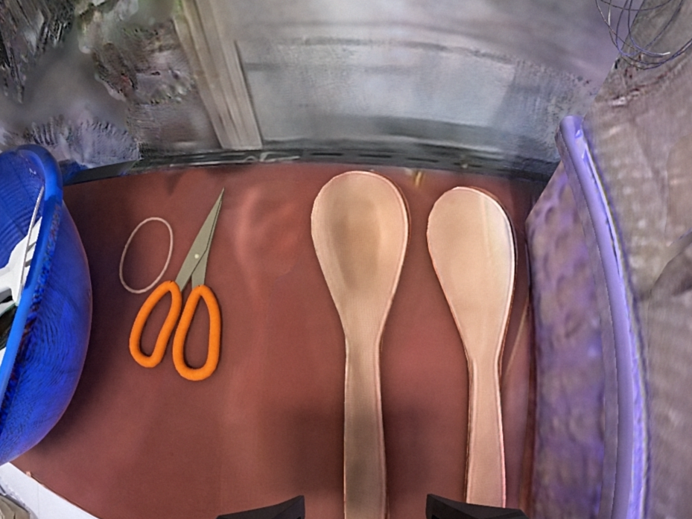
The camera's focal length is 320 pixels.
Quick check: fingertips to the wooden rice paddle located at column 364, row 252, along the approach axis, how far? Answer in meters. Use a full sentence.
The gripper's remaining advance to be level with the wooden rice paddle located at column 364, row 252 is 0.102 metres.
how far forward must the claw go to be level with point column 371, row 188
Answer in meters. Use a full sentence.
The along-axis distance from the fingertips to point column 371, row 188 works out to 0.119 metres.
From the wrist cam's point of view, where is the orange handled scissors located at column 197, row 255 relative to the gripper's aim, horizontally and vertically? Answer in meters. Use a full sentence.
Getting the TCP in line with the orange handled scissors located at column 197, row 255 takes 0.149 metres to the left and 0.163 metres up.
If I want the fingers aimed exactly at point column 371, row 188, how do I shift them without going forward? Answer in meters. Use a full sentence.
To point right at point column 371, row 188, I need to shift 0.010 metres to the right and 0.230 metres up.
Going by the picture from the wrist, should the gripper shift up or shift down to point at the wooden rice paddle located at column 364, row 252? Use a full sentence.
Judging by the wrist camera, the tool tip reaches alignment with the wooden rice paddle located at column 364, row 252 by moving up.
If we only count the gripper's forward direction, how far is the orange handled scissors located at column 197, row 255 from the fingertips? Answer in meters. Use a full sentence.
Along the tool axis, the orange handled scissors located at column 197, row 255 sits beyond the tool tip by 0.099 metres.
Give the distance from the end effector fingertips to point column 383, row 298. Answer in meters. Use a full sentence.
Point column 383, row 298 lies roughly 0.152 metres from the fingertips.
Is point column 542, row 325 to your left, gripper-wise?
No
